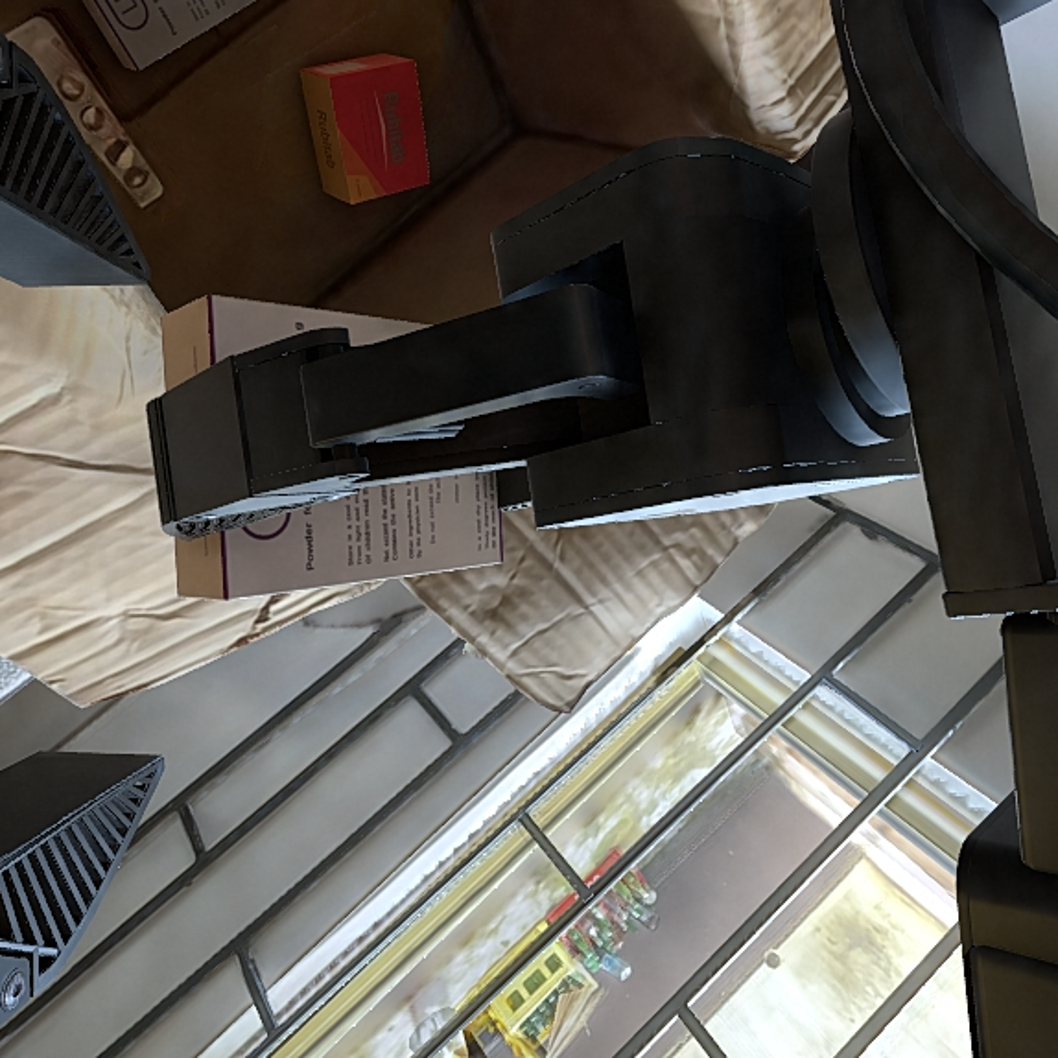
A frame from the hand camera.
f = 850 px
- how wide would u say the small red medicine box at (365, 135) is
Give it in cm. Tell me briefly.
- 6.3 centimetres, roughly.
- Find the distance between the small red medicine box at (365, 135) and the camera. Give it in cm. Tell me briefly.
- Maybe 47.1 centimetres.
